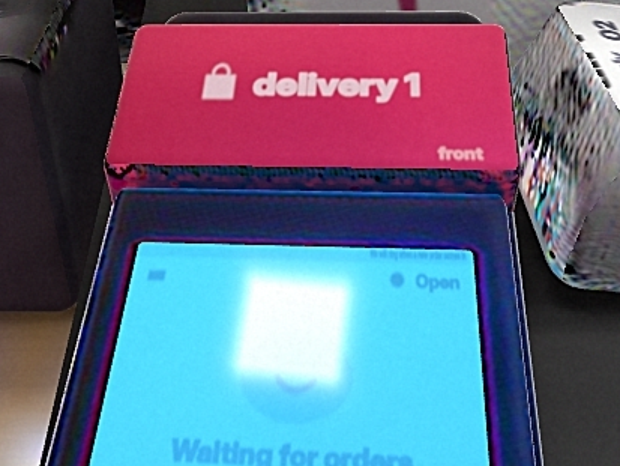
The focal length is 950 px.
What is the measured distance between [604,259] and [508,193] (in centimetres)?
4.3

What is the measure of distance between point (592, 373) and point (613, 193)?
40 mm

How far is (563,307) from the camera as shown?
23.5 centimetres

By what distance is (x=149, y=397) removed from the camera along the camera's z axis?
15.7cm

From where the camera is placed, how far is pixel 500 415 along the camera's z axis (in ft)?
0.506

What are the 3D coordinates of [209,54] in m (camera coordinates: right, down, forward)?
(-0.022, -0.038, 0.207)

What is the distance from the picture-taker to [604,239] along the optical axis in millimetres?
215

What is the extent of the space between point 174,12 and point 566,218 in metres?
0.211

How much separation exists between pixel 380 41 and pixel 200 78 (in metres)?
0.039

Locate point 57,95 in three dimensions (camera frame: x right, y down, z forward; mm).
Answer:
(-95, -52, 355)

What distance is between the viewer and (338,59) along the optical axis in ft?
0.671

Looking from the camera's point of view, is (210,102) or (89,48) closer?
(210,102)

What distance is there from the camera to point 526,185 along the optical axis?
9.66 inches

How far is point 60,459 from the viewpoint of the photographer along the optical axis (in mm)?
149

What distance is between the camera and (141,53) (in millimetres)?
208

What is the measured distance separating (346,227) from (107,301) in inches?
1.85

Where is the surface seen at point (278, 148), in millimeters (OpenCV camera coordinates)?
(-6, -17, 189)

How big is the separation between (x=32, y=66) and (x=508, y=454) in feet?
0.783

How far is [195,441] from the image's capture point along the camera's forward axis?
0.151m
